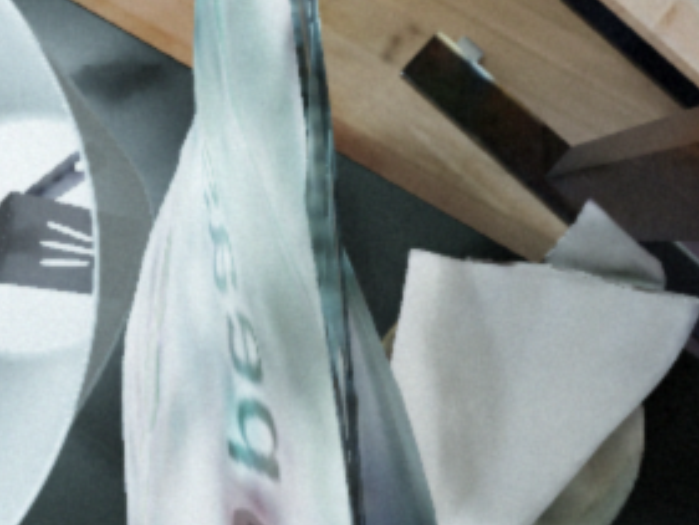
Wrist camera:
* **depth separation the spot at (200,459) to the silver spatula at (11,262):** 0.399 m
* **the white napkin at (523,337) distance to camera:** 0.576 m
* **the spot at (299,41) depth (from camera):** 0.065 m
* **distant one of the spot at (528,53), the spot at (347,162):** the spot at (528,53)
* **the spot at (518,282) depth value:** 0.559 m
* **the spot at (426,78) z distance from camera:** 1.300 m
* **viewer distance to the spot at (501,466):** 0.589 m
